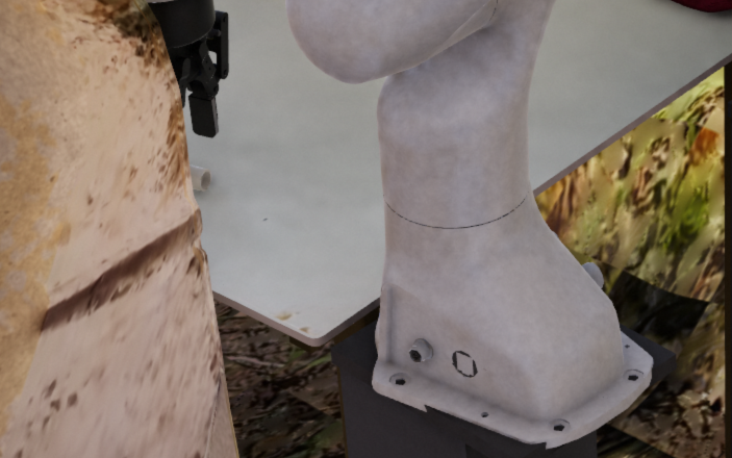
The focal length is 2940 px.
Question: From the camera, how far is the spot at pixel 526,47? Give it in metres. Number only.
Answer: 2.10

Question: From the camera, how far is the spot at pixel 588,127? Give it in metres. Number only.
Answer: 2.51

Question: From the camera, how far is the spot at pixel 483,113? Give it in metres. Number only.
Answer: 2.11

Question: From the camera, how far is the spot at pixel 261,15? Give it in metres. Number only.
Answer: 2.71

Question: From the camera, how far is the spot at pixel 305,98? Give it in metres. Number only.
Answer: 2.58

